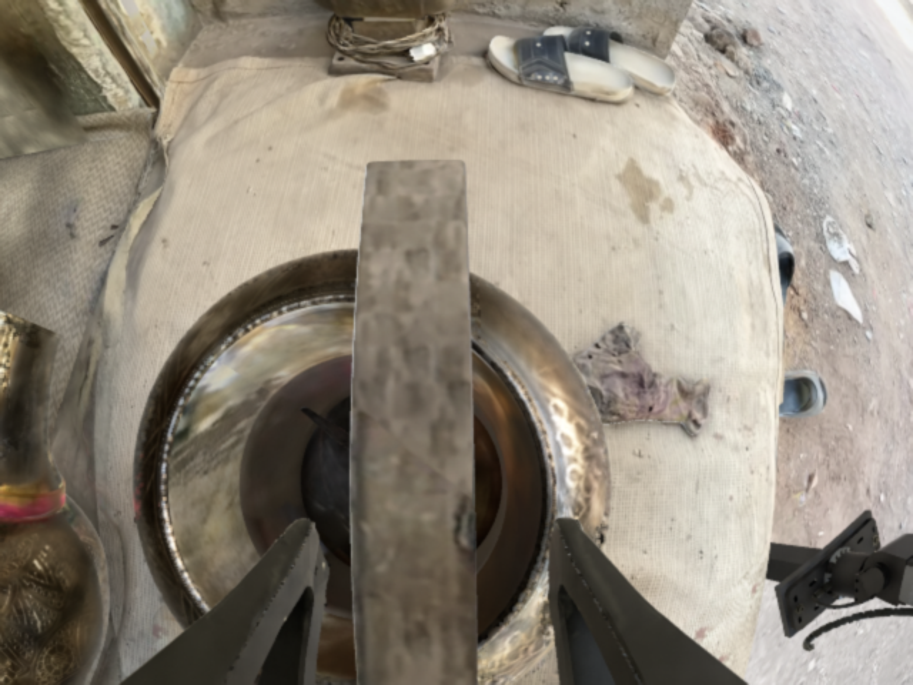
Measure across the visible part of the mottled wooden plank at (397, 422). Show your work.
Actual size ≈ 3.6 cm
Edge pixels: (351, 424), (473, 421)
Apparent size = sqrt((473 - 351)^2 + (424 - 421)^2) = 122 px
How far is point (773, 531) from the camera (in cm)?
79.7
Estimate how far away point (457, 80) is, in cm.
62.7
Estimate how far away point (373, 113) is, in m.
0.601
